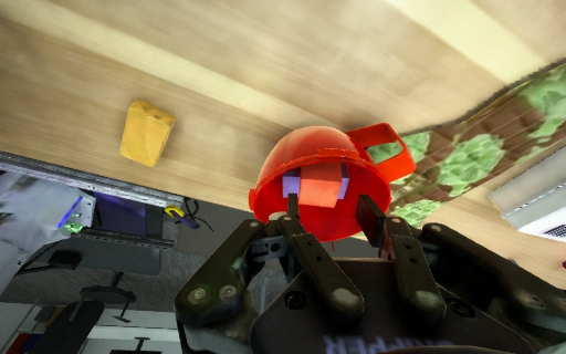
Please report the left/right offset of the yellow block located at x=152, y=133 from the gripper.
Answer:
17.2 cm to the left
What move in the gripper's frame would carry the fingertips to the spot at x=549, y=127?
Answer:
24.6 cm to the right, 5.0 cm up, 8.2 cm forward
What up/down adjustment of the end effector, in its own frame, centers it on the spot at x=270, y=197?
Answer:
3.7 cm down
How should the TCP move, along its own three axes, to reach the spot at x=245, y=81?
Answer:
7.0 cm to the left, 9.5 cm up, 7.1 cm forward
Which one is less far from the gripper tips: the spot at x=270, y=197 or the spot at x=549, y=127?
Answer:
the spot at x=270, y=197
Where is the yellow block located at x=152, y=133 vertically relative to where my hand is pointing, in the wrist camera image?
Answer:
4.5 cm up
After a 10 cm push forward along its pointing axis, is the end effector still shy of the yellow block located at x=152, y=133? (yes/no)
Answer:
no
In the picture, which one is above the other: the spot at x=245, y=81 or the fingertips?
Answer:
the spot at x=245, y=81
